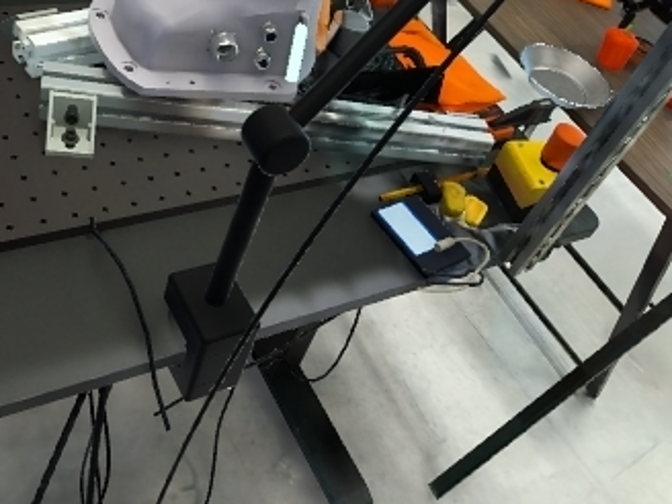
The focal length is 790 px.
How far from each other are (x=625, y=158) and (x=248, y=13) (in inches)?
22.08

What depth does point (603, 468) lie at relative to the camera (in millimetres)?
1570

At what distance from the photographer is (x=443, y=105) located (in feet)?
2.913

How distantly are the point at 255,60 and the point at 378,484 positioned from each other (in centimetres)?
90.3

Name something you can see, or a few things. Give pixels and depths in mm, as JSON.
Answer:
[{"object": "silver pan", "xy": [537, 60], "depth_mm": 1091}, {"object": "power pack", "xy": [423, 230], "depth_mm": 777}]

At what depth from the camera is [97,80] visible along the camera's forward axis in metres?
0.721

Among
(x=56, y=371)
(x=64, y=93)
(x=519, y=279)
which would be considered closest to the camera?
(x=56, y=371)

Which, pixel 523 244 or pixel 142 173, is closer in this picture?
pixel 142 173

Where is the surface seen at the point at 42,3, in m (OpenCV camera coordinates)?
(-0.315, -0.268, 0.846)

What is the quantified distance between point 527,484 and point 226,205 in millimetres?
1011

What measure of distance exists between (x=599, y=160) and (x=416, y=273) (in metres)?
0.199

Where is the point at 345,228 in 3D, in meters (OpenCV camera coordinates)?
(0.010, -0.023, 0.760)

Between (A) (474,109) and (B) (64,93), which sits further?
(A) (474,109)

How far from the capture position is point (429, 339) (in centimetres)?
164.3

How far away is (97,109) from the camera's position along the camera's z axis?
0.723 metres

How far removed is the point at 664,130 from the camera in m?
1.089

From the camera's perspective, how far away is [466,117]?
0.854 metres

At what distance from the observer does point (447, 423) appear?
5.009 feet
